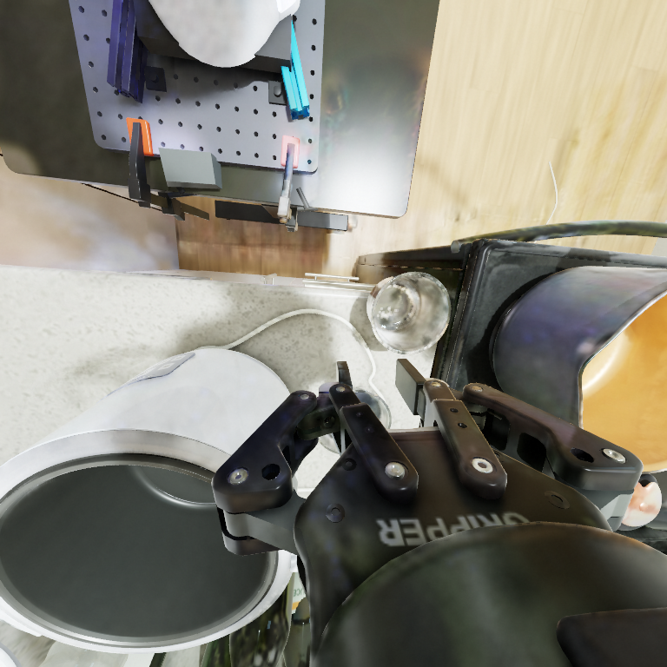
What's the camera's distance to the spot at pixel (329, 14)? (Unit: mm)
315 millimeters, roughly.

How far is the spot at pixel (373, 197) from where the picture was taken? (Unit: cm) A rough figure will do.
About 38 centimeters from the camera.

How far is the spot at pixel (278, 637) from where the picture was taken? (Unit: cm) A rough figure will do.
34 centimeters, roughly.

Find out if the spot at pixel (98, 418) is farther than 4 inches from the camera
Yes

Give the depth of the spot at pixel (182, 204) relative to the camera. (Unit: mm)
I'd estimate 446 millimeters.

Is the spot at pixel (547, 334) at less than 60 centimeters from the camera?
Yes

